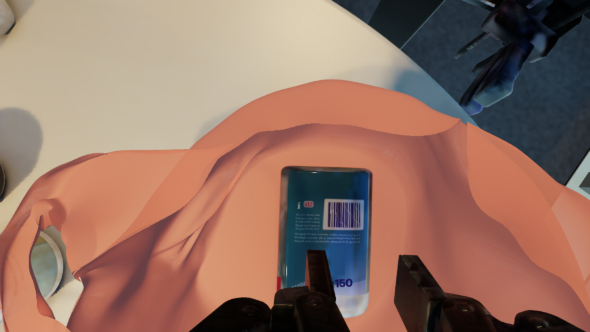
From where the picture was taken, the point at 296,250 is about 258 mm away.
In camera coordinates, the point at 291,257 has a depth of 258 mm.
Comparing the point at 587,120 and the point at 156,124, the more distant object is the point at 587,120.
Straight-line distance, the point at 587,120 to the point at 337,208: 1453 mm.
Weighing the point at 337,208 against the point at 431,310 for camera distance, the nearer is the point at 431,310.
Taking depth into account, the point at 427,37 and the point at 156,124 are 1254 mm apart.
Going straight from the point at 296,250 to the point at 431,310 covers 136 mm.
The estimated depth of the point at 427,37 from the camera is 1369 mm.
